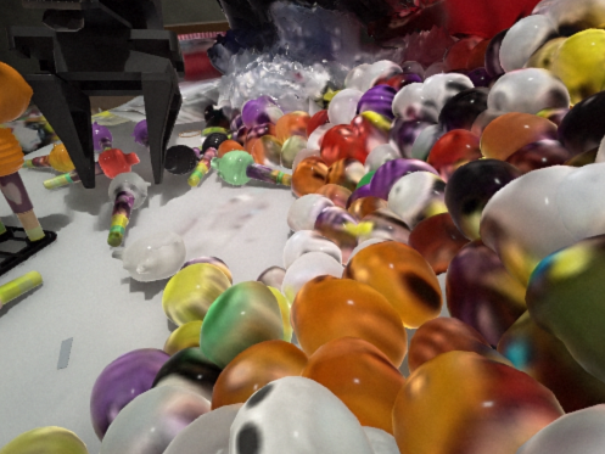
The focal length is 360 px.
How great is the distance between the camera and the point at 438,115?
0.808 feet

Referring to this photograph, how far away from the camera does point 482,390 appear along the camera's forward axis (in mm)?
63

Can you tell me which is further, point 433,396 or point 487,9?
point 487,9

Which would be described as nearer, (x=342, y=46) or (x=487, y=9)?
(x=487, y=9)

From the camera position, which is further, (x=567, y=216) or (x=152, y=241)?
(x=152, y=241)

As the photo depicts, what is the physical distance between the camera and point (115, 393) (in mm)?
116

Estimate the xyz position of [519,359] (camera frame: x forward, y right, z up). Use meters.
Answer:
(0.101, 0.060, -0.037)

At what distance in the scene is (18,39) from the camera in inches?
9.02

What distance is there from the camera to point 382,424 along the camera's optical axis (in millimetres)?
81

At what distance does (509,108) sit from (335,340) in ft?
0.56

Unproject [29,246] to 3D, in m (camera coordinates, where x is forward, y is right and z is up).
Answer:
(0.243, -0.182, -0.013)

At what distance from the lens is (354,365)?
85mm

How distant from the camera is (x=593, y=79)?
0.19 metres

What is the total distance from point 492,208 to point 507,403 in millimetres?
68

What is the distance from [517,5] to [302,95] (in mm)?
202

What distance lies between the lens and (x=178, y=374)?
0.11 metres

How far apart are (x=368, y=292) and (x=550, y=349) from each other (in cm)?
5.0

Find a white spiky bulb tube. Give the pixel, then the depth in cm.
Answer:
[125, 185], 27.2 cm
